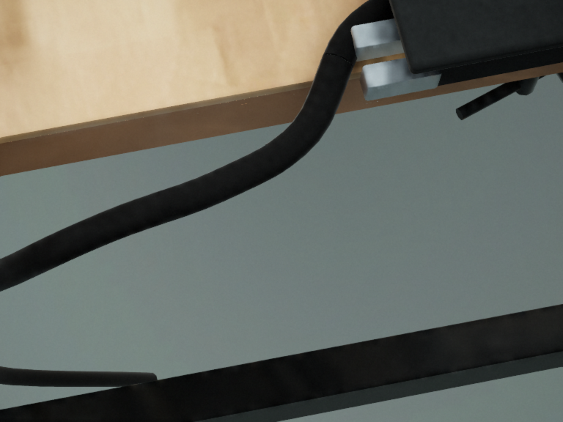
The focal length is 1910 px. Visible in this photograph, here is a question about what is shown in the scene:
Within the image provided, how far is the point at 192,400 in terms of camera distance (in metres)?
1.148

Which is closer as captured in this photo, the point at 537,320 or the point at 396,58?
the point at 396,58

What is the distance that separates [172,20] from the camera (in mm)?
608

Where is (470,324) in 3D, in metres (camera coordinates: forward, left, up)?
(1.179, -0.117, -0.070)

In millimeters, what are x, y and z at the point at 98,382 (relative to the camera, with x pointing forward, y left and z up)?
(1238, 119, -111)

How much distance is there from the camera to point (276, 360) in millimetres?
1161

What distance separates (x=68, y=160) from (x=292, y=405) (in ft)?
1.851

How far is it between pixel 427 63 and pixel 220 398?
59.7 centimetres

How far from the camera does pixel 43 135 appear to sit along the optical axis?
0.594 m

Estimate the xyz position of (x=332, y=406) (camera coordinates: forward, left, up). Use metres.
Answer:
(1.180, -0.031, -0.121)

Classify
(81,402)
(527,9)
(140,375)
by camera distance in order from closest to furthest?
(527,9)
(81,402)
(140,375)

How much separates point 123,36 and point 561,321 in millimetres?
633

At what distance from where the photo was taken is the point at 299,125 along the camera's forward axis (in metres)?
0.588

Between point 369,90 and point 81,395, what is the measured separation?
0.592m

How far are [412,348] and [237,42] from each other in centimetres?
58.8

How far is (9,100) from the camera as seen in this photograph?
0.593m

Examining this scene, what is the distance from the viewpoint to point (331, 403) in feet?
3.850

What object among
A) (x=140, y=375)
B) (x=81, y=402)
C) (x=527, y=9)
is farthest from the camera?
(x=140, y=375)

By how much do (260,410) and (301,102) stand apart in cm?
56.0

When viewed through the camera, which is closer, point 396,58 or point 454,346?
point 396,58

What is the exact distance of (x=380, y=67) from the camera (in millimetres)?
591

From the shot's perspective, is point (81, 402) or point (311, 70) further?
point (81, 402)

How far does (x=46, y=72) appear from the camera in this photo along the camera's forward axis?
59.8 cm
